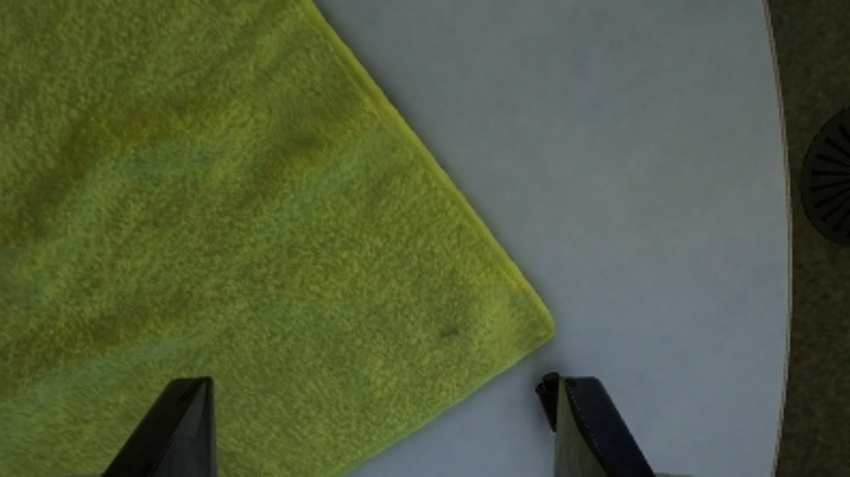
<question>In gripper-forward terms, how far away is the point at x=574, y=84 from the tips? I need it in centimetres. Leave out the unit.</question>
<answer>22.3</answer>
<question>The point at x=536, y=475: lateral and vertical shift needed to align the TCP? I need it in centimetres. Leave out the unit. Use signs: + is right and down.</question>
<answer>(+6.8, +14.8)</answer>
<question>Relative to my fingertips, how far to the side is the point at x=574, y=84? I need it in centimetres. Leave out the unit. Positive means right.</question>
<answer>+7.8</answer>
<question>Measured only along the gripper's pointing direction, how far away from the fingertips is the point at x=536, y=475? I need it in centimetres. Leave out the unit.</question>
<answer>20.5</answer>
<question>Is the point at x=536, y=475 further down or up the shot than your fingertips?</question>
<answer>down</answer>
